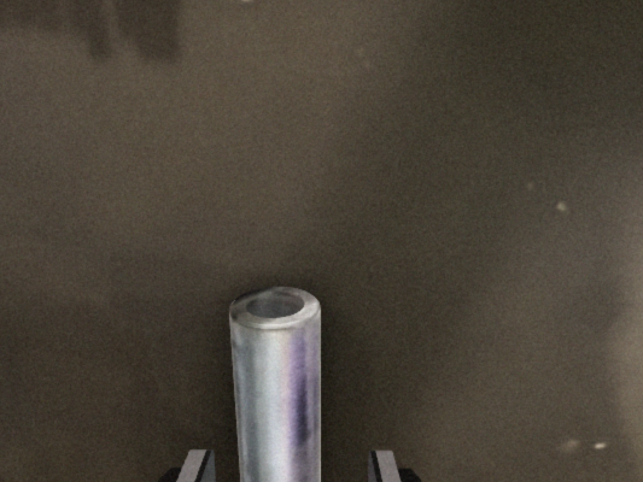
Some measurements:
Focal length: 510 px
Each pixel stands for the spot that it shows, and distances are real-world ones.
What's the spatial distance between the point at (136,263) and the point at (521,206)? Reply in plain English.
Close to 5.3 in.

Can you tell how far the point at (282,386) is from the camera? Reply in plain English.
I'd estimate 6.4 in.

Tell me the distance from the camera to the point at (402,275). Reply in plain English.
7.3 in or so.

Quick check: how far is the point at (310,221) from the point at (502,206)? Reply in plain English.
roughly 2.6 in

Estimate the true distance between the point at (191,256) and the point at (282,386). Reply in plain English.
They're about 2.2 in apart.

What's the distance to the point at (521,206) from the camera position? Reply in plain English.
Close to 7.0 in.

